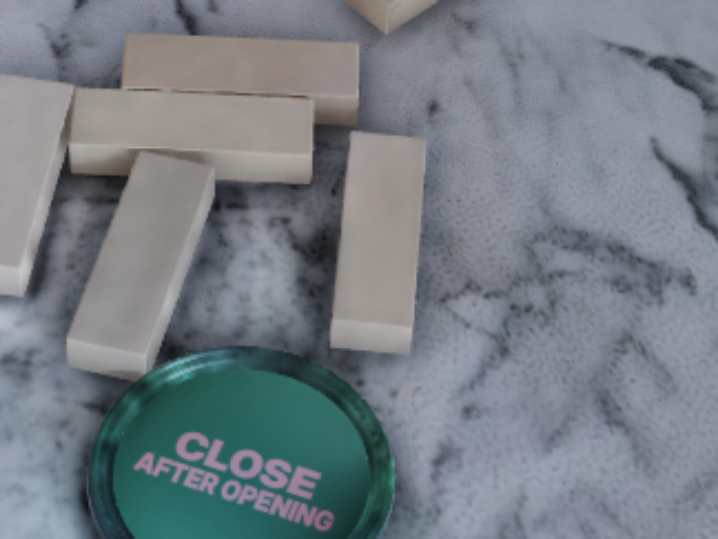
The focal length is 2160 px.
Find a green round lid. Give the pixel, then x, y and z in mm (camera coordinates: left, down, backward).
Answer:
(286, 495), at (20, 64, -612)

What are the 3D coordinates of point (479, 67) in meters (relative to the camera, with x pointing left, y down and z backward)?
(-0.041, -0.068, -0.724)

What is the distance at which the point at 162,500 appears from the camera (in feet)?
2.00

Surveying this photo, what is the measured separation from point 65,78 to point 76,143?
0.142 ft

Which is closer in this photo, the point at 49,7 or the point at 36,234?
the point at 36,234

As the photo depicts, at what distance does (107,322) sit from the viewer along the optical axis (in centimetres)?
63.2

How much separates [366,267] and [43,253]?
10.0 cm

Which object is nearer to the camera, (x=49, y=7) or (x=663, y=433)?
(x=663, y=433)

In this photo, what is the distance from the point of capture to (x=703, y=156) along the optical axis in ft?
2.32

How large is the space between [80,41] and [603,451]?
8.88 inches

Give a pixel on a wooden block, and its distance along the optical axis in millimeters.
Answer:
(388, 187), 670 millimeters

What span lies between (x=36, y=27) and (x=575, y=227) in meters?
0.19

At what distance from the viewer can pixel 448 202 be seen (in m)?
0.69

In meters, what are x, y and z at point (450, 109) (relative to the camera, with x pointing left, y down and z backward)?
(-0.030, -0.053, -0.712)

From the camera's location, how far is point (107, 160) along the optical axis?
2.226 ft

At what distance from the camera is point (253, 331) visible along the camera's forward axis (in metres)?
0.65

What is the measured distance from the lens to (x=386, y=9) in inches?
28.36

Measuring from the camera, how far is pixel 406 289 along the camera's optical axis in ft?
2.12
